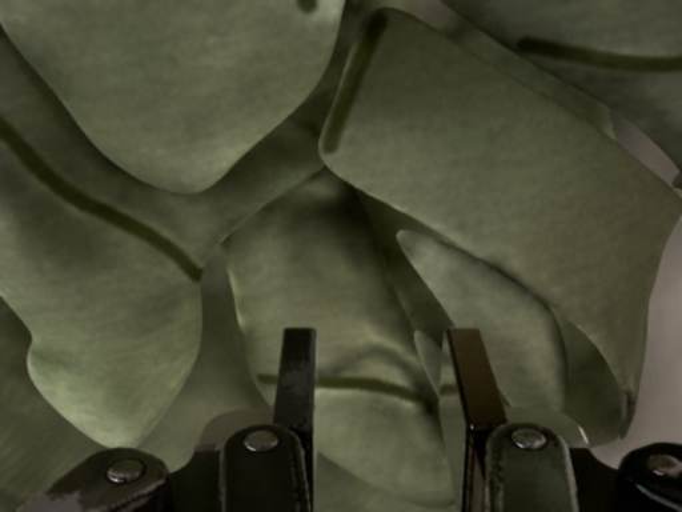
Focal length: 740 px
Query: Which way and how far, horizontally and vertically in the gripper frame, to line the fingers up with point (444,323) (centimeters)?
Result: right 2.3 cm / down 2.3 cm
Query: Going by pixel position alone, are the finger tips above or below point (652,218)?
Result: below
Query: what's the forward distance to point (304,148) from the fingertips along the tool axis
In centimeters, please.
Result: ~4.2 cm
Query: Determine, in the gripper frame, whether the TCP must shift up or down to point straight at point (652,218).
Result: up
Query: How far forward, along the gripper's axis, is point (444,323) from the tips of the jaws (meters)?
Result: ~0.067 m
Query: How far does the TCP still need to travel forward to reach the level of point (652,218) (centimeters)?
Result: ~2.8 cm
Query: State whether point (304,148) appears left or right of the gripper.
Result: left
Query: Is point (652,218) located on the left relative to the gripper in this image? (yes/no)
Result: no
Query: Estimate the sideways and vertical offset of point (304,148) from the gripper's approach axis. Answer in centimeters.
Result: left 1.7 cm / up 3.7 cm
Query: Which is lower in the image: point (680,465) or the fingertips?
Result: point (680,465)
